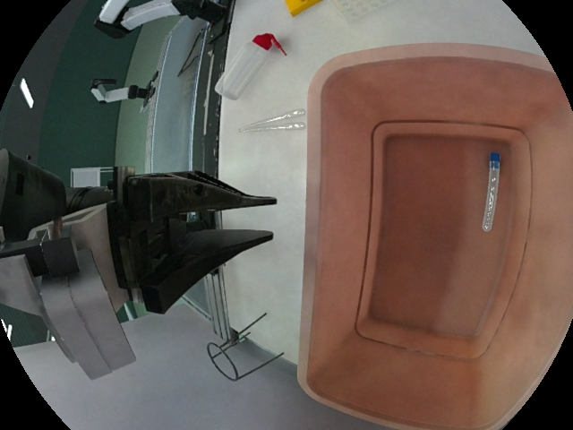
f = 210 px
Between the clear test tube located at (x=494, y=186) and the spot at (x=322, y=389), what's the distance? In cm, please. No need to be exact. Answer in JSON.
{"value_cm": 27}

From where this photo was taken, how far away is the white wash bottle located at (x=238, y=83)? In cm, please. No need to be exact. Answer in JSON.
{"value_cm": 32}

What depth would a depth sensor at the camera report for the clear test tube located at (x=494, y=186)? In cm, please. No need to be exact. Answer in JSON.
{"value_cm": 14}

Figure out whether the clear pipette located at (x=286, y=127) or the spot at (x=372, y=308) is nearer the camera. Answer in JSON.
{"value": "spot at (x=372, y=308)"}

